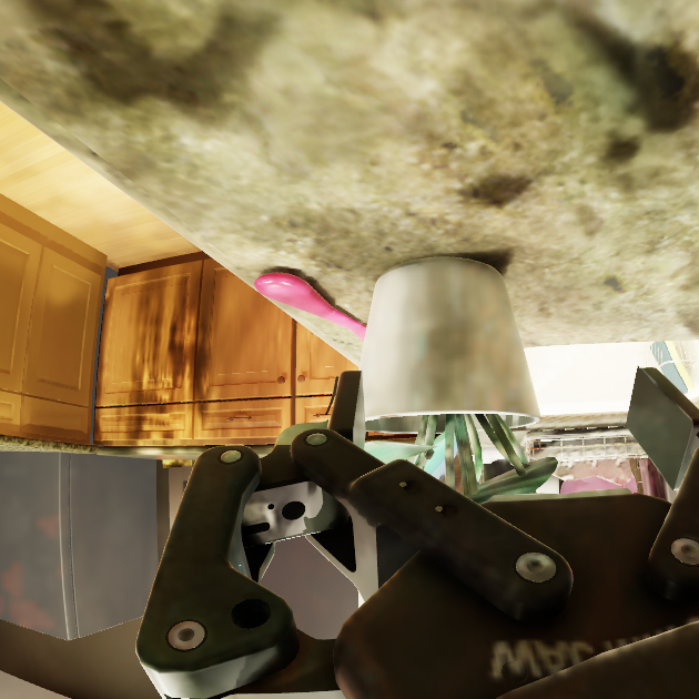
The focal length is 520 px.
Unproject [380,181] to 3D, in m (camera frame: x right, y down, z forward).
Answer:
(0.009, -0.052, 0.156)

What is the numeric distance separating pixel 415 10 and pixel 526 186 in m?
0.080

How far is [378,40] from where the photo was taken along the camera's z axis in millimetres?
99

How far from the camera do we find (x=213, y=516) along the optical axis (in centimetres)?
8.9

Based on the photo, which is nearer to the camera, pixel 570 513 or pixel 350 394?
pixel 570 513

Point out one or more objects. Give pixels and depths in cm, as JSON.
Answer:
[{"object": "pink plastic knife", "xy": [283, 285], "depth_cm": 22.4}]

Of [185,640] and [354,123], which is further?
[354,123]

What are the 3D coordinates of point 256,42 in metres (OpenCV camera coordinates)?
(-0.021, -0.066, 0.099)

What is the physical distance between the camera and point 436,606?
69mm

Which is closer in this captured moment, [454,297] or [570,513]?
[570,513]

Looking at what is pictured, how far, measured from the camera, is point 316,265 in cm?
22.1

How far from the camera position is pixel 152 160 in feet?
0.458

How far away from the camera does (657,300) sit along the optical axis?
9.75 inches

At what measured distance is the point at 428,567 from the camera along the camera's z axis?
0.077 m

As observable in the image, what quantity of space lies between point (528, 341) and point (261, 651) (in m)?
0.311

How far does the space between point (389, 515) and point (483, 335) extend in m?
0.123

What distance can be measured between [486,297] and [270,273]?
0.091m

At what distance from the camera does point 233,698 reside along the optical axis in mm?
63
